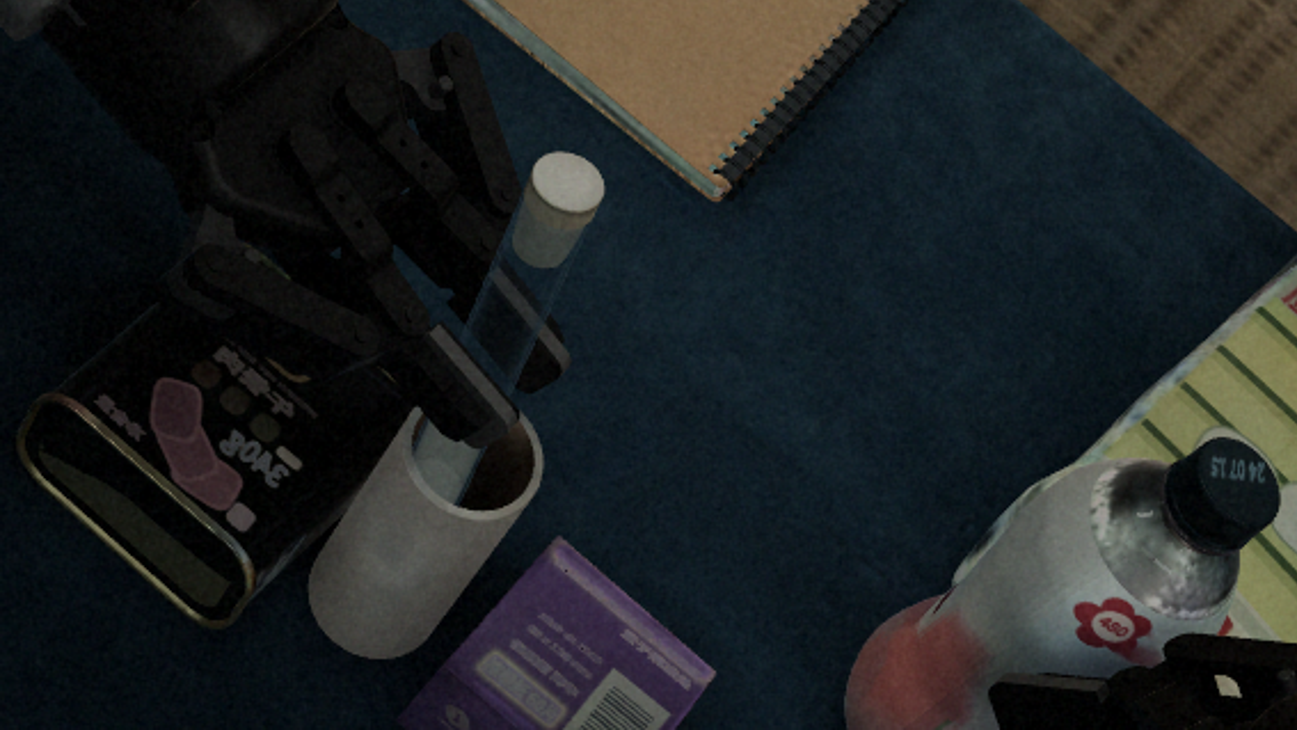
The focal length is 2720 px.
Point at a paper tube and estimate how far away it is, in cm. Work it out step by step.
Position in the image: (390, 568)
Endpoints: (364, 486), (482, 563)
Size in pixels = √((482 − 364)² + (563 − 486)²) = 141 px
Real size ≈ 4.4 cm
Depth = focal length × real size / size in pixels = 2720 × 4.4 / 141 = 84.9 cm
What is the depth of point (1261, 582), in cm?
98.3
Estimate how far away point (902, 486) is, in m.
1.024
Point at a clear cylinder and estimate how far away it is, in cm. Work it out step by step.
Position in the image: (499, 342)
Endpoints: (485, 280), (551, 309)
Size in pixels = √((551 − 485)² + (309 − 280)²) = 72 px
Real size ≈ 2.0 cm
Depth = focal length × real size / size in pixels = 2720 × 2.0 / 72 = 75.6 cm
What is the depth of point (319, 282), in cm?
78.5
